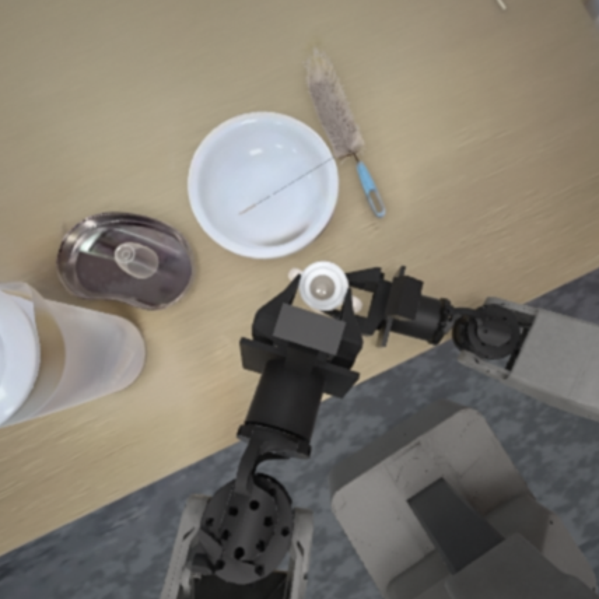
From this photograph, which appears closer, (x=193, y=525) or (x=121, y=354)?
(x=193, y=525)

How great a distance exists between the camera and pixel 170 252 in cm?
51.4

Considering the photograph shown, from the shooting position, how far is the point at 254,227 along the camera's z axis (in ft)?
1.675

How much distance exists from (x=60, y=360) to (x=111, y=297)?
18.8 centimetres

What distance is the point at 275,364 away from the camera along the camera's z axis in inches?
11.14

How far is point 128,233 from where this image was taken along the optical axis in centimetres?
52.1

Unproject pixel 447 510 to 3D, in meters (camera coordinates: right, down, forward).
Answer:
(0.351, 0.500, 0.761)

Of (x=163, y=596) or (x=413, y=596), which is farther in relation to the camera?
(x=413, y=596)

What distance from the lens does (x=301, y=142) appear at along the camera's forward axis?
0.484 metres

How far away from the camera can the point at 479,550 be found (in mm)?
603

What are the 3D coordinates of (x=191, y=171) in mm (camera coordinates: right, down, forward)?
(-141, -168, 469)

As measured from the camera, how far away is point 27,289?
0.322m

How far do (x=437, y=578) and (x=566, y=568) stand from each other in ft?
0.964

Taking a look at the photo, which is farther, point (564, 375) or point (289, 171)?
point (289, 171)

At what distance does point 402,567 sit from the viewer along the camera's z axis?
0.869 m

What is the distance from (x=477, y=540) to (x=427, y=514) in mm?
175

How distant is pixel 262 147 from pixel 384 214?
0.202m
